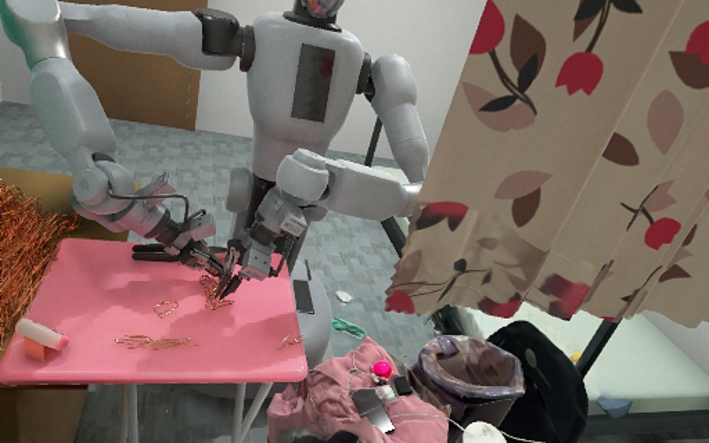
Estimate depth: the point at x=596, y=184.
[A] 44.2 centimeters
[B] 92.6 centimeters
[B] 92.6 centimeters
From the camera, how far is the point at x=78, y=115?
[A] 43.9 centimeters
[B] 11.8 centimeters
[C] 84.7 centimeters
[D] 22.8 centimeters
[C] 84.7 centimeters
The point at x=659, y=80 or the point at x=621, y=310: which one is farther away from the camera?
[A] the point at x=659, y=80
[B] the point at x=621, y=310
[B] the point at x=621, y=310
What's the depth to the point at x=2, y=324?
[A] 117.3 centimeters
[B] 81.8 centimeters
[B] 81.8 centimeters
